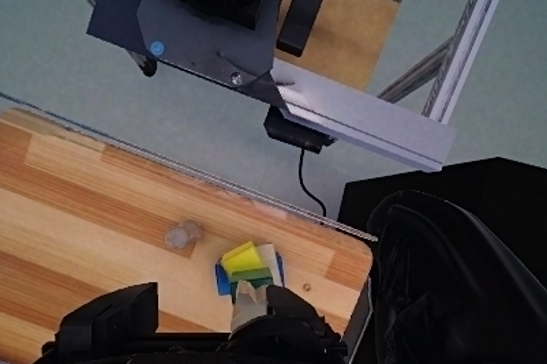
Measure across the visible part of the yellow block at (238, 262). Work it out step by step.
Actual size ≈ 2.8 cm
Endpoints: (225, 269), (257, 253)
Size in the image = √((257 - 225)² + (269 - 253)²) = 36 px
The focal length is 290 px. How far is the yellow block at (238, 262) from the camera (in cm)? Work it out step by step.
Depth = focal length · actual size / size in the image = 290 · 2.8 / 36 = 22.6 cm
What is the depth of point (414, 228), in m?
0.401
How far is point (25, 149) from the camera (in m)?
0.283
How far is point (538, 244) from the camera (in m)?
0.340
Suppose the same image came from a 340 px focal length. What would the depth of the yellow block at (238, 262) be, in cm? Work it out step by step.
Depth = focal length · actual size / size in the image = 340 · 2.8 / 36 = 26.4 cm
